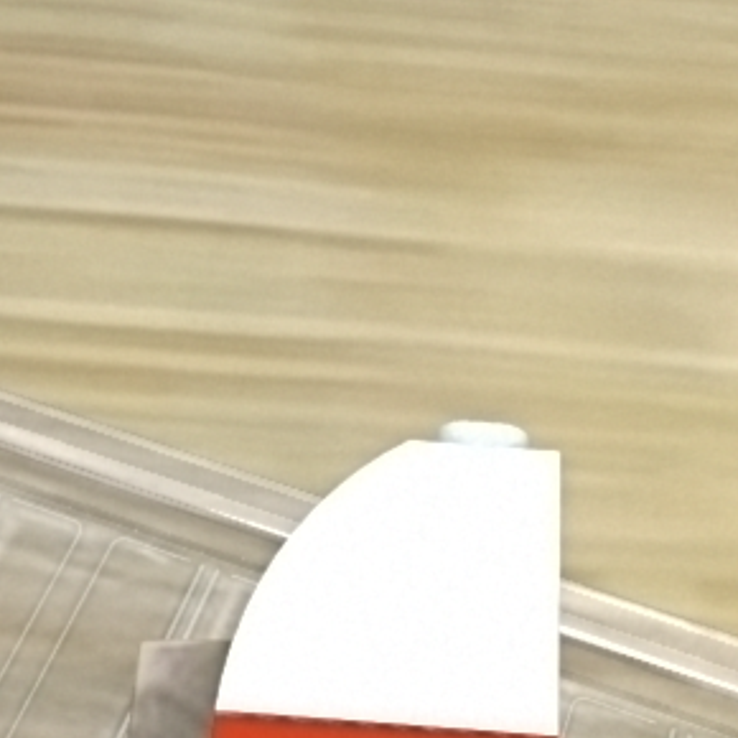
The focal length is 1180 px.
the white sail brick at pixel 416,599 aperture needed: 0.029 metres
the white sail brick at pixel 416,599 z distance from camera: 0.115 metres
